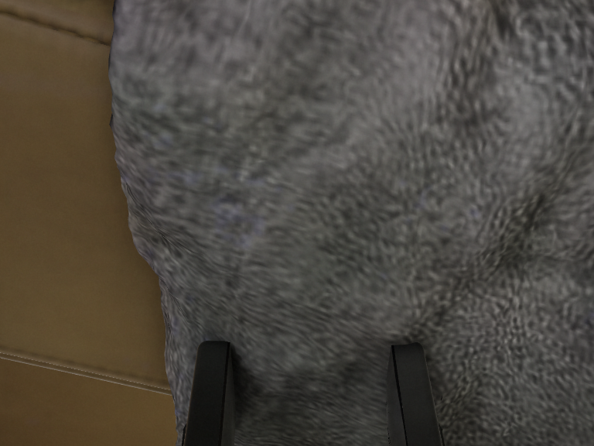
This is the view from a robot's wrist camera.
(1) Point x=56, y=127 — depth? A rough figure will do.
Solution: 15 cm.
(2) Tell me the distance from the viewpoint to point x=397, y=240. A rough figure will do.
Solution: 12 cm.
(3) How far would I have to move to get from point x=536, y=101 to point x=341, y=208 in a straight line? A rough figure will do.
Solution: 4 cm.
